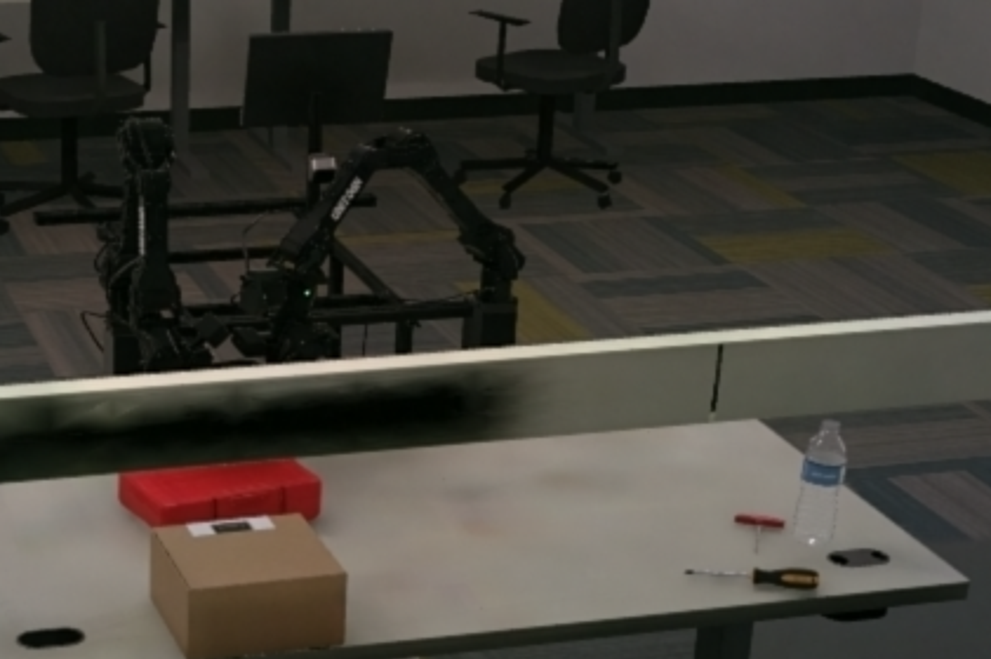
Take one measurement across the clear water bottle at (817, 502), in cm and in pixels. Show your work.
Real span ≈ 18.4 cm
Opposite edges: (810, 545), (829, 433)
Span in the image = √((829 − 810)² + (545 − 433)²) = 114 px
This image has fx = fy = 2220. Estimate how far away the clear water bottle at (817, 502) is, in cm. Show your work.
Depth = focal length × real span / span in the image = 2220 × 18.4 / 114 = 358.3 cm
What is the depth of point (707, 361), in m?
3.119
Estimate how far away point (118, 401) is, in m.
2.928
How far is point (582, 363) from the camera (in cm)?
307.3
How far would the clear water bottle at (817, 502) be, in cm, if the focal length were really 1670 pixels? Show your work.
Depth = focal length × real span / span in the image = 1670 × 18.4 / 114 = 269.5 cm
